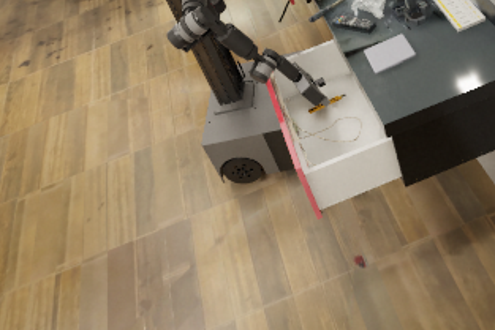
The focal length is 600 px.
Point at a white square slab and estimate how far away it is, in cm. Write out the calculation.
Pixel: (400, 48)
Opposite edges: (370, 62), (409, 44)
Size in the image = √((409 − 370)² + (62 − 44)²) = 43 px
Real size ≈ 13.5 cm
Depth = focal length × real size ÷ size in the image = 600 × 13.5 ÷ 43 = 188.4 cm
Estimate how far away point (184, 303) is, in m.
2.455
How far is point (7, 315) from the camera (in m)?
2.629
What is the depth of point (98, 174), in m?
3.171
